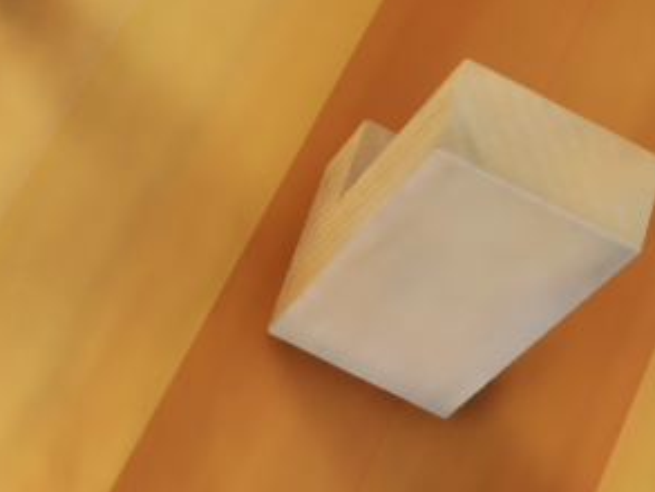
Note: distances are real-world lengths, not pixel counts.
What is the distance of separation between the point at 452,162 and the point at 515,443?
67 millimetres

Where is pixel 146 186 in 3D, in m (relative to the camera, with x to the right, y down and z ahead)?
(-0.025, -0.008, 0.335)

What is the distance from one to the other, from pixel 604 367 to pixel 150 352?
6.9 centimetres

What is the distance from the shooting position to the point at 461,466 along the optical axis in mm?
336

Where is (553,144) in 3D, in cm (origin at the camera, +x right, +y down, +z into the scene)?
(2.7, -1.2, 29.3)

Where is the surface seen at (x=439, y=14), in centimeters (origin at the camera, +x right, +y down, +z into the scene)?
(1.7, -3.5, 36.8)

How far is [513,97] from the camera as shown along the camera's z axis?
29.3 centimetres

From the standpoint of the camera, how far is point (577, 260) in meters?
0.296

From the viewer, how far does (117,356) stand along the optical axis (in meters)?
0.323

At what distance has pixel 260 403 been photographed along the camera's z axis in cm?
32.8

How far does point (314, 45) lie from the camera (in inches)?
14.04

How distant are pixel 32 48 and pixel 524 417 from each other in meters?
0.086

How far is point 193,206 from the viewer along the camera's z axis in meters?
0.337

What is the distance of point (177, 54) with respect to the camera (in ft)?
1.138

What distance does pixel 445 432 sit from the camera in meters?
0.337
